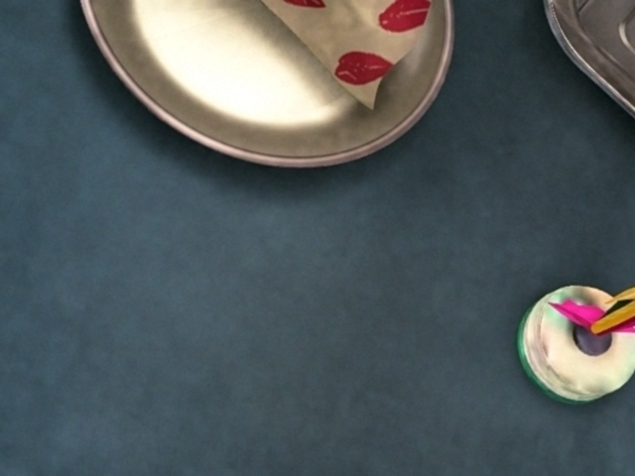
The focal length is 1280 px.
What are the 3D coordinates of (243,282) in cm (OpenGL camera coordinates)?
(-2.4, -1.4, -41.4)

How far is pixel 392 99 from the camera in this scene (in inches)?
17.71

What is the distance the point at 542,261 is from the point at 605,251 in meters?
0.027

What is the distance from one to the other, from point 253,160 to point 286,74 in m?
0.046

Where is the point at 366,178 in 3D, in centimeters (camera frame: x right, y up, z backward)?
(1.7, 2.0, -44.2)

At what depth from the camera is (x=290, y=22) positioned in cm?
43.3

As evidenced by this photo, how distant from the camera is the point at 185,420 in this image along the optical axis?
0.392 metres

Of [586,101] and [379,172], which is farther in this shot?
[586,101]

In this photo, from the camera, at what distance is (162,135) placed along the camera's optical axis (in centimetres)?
42.3

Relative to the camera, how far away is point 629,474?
0.435 metres

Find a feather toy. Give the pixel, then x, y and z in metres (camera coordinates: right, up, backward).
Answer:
[587, 328], at (0.090, -0.030, -0.423)

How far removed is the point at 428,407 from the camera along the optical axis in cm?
41.9

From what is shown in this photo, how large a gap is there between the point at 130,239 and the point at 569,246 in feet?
0.521

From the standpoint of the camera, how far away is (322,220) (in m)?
0.431

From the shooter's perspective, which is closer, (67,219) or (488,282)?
(67,219)

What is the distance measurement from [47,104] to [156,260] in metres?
0.062

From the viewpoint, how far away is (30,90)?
41.4 centimetres

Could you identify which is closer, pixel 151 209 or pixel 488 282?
pixel 151 209
